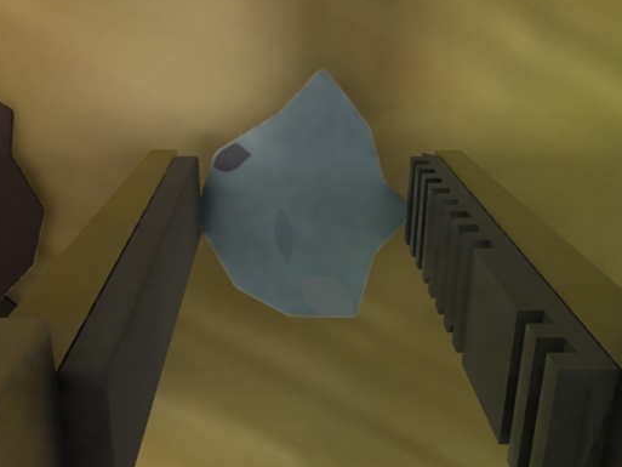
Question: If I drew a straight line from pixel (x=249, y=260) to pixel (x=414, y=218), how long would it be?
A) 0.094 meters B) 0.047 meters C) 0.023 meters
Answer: C

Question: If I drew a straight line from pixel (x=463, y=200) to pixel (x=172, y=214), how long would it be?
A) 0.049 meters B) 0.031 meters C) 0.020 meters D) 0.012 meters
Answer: B

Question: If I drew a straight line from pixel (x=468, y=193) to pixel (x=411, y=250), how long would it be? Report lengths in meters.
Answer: 0.016 meters.

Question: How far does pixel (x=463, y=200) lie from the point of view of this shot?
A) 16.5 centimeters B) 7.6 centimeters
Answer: B

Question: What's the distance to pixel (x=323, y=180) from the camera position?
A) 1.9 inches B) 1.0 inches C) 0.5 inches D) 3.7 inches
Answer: D

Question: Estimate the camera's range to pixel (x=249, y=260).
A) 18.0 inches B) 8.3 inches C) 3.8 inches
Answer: C

